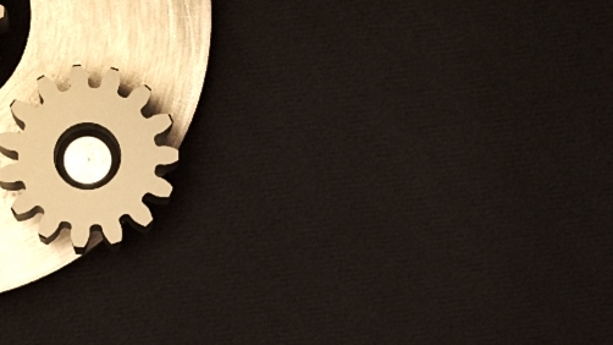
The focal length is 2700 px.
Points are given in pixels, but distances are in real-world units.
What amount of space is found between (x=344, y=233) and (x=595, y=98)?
69 millimetres

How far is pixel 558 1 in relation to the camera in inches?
25.99

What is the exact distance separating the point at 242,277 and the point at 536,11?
0.097 meters

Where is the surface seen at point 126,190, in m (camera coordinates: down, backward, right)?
(0.004, -0.614, -0.041)

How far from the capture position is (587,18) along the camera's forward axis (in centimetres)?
66.0

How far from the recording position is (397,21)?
0.657 meters

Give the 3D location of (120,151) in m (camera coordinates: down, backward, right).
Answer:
(-0.005, -0.615, -0.042)

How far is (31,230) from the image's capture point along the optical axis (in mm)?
637

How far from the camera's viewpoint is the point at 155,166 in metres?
0.618

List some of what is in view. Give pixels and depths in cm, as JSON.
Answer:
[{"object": "silver gear", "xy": [94, 211], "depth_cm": 61.3}]

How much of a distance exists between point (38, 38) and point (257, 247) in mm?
72

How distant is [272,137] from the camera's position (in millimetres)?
652

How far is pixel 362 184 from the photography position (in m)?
0.653

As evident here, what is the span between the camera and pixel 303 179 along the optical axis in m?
0.652

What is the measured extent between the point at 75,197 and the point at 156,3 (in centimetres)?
5.8
